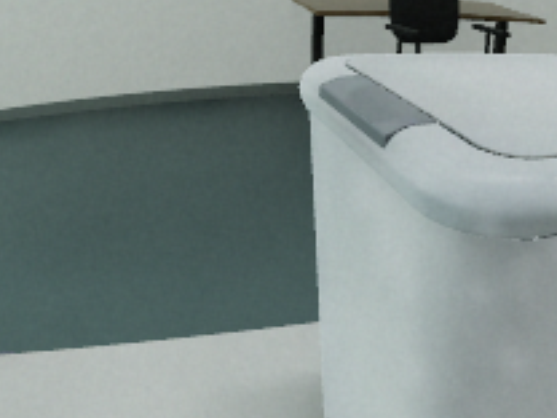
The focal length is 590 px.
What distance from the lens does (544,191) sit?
179mm

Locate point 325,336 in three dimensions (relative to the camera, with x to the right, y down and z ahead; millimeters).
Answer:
(30, 83, 375)

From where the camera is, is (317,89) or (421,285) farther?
(317,89)

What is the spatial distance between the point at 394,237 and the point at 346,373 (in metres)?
0.139

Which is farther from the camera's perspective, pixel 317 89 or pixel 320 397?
pixel 320 397

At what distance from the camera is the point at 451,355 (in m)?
0.219

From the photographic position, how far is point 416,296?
223mm

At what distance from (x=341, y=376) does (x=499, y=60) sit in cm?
21.9

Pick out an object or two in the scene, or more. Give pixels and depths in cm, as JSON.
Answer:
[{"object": "white trash can", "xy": [523, 387], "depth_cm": 23.1}]

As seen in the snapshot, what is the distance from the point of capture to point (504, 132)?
0.691 ft

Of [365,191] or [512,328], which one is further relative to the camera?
[365,191]

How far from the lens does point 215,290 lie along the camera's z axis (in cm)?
202.4

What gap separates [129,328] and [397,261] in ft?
5.664

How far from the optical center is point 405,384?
9.82 inches

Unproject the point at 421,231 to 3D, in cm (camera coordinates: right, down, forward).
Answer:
(5.2, 0.8, 20.9)

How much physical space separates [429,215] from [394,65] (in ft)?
0.435

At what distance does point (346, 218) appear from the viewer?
0.945 feet

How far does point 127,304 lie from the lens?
76.93 inches
